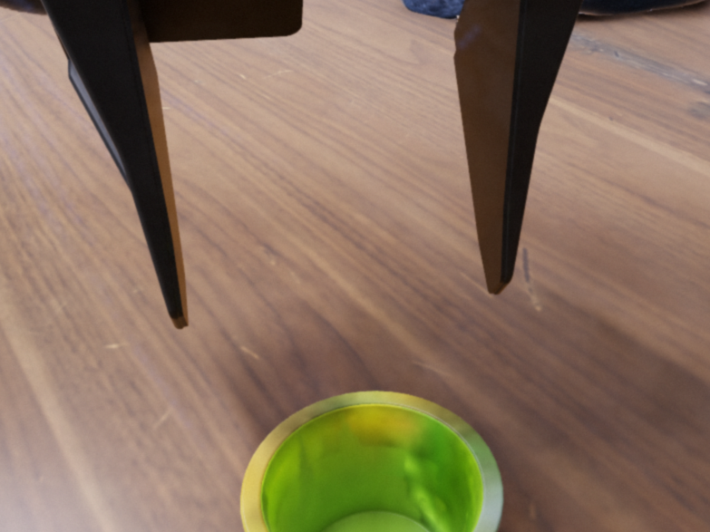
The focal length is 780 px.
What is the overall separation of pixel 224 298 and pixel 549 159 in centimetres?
16.7

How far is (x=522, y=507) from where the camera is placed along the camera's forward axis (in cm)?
20.6

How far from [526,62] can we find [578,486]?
116mm

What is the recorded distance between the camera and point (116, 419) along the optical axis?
238mm

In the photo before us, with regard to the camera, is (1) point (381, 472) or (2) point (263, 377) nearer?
(1) point (381, 472)

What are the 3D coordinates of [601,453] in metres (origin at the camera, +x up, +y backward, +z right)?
(-0.053, -0.220, 0.070)

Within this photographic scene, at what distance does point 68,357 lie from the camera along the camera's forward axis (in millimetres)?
261

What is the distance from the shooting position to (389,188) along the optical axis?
0.34m

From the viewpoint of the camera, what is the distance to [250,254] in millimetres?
305

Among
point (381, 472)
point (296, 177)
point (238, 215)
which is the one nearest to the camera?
point (381, 472)

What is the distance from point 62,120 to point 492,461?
1.048 feet

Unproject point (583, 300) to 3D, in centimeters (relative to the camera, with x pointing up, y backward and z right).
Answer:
(-1.2, -27.5, 8.1)

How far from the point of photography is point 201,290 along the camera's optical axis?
28.8 cm

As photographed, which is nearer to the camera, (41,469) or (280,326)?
(41,469)

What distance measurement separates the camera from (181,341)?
10.46 inches

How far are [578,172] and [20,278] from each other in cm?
23.6

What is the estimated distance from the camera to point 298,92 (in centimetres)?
42.6

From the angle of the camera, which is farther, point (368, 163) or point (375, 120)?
point (375, 120)

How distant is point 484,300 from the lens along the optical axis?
27.7 cm

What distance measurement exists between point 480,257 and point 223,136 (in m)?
0.16

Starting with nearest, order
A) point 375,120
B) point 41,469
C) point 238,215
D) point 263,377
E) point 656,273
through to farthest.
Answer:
point 41,469 < point 263,377 < point 656,273 < point 238,215 < point 375,120

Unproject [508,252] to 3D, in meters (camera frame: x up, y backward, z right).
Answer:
(0.003, -0.181, 0.036)

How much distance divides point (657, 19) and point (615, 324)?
0.32 metres
